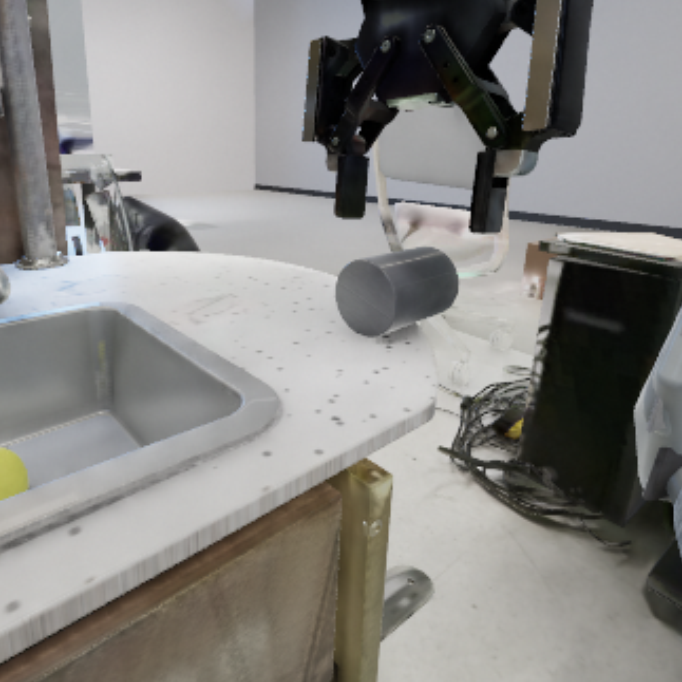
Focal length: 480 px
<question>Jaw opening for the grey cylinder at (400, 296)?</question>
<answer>about 4.2 centimeters</answer>
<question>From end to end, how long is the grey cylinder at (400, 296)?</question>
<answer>about 7.4 centimeters</answer>
